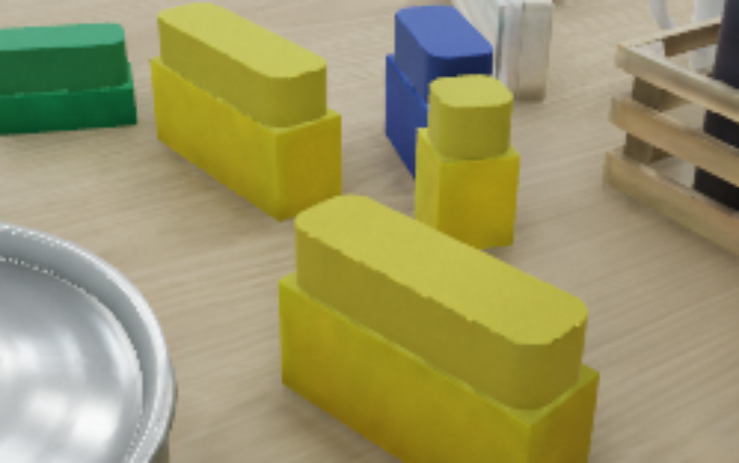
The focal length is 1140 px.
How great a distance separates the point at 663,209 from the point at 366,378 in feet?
0.59

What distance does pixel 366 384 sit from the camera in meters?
0.33

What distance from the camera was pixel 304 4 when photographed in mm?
668

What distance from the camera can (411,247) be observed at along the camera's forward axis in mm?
317

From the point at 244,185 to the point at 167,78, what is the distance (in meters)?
0.06

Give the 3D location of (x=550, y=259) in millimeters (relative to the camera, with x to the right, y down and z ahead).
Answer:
(68, 11, 424)

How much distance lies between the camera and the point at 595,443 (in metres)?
0.33

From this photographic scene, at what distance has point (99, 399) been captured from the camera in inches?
10.54

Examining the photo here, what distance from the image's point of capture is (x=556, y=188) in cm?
47.3

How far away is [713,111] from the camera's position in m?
0.42

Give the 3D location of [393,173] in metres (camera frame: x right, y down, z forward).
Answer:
(0.010, -0.024, 0.483)

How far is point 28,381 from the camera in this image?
263mm

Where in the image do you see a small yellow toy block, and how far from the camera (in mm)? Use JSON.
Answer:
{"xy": [488, 170], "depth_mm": 414}
